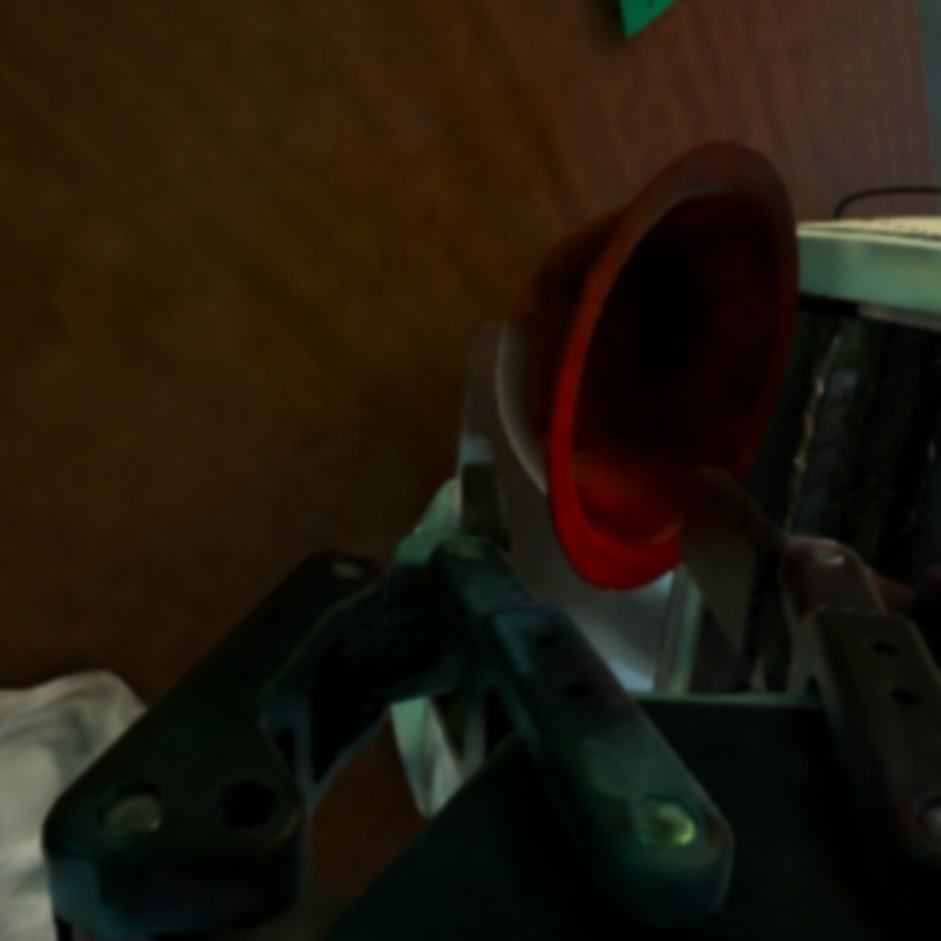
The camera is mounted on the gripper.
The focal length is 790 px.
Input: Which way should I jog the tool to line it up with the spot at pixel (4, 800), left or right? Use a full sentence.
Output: In this image, the spot at pixel (4, 800) sits on the gripper's left.
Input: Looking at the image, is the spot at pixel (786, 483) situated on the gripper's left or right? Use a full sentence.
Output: The side of the gripper that the spot at pixel (786, 483) is on is the right.
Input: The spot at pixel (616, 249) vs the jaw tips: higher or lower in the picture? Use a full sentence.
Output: In the picture, the spot at pixel (616, 249) appears higher than the jaw tips.
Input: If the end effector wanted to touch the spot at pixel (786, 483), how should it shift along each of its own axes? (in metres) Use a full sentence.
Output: The fingertips will meet the spot at pixel (786, 483) after a gripper-frame move of 0.176 meters to the right, 0.119 meters down and 0.278 meters forward.
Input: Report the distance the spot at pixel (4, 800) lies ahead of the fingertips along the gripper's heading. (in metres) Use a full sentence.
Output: Moving straight along its axis, the tool tip reaches the level of the spot at pixel (4, 800) after 0.011 meters.
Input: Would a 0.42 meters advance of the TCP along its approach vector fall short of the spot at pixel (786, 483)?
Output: no
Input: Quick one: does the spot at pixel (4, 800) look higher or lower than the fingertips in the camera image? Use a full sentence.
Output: In the camera image, the spot at pixel (4, 800) appears lower than the fingertips.
